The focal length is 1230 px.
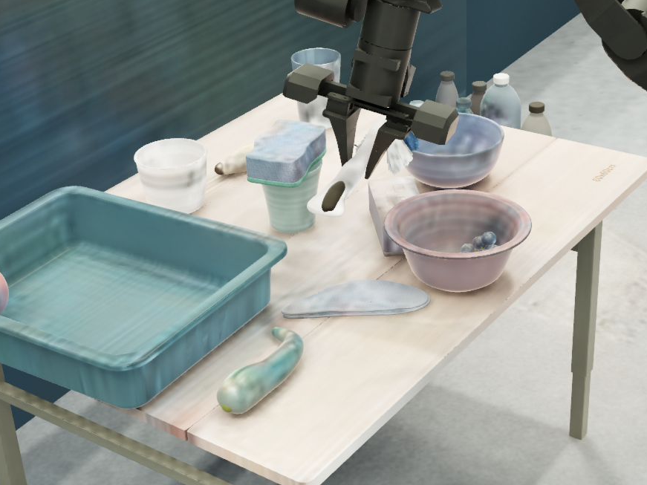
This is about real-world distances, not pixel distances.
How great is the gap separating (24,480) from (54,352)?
1.299ft

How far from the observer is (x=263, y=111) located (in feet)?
6.168

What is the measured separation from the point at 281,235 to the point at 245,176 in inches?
7.15

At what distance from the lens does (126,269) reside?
1466 mm

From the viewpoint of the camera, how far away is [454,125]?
4.353 feet

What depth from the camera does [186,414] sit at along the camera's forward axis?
121.5 centimetres

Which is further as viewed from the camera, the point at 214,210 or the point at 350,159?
the point at 214,210

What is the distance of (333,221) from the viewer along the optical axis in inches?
61.22

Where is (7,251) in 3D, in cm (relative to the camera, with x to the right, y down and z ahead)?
(-36.9, 1.0, 144.0)

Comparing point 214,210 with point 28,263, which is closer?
point 28,263

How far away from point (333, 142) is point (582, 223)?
1.347 ft

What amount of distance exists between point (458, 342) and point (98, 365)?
0.379m

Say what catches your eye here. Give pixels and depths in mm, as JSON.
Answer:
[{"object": "kitchen sponge", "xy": [304, 147], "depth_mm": 1470}, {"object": "green tray", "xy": [89, 280], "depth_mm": 1446}, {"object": "reddish bowl", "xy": [426, 250], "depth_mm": 1331}, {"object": "whitish round container", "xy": [171, 169], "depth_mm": 1543}]

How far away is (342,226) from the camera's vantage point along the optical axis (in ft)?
5.058

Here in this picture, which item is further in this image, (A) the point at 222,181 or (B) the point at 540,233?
(A) the point at 222,181

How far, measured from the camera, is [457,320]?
1340 millimetres

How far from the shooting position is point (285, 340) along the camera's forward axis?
1280 millimetres

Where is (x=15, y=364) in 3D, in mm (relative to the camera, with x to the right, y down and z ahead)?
(-320, 127, 1285)
